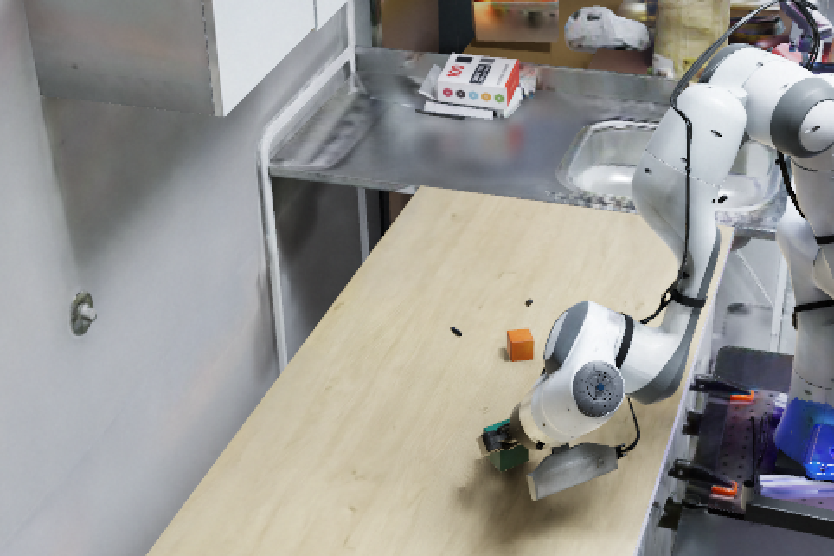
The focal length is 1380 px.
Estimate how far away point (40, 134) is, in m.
2.148
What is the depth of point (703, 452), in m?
2.240
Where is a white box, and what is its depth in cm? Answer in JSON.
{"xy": [492, 84], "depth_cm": 311.9}
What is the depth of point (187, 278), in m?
2.727
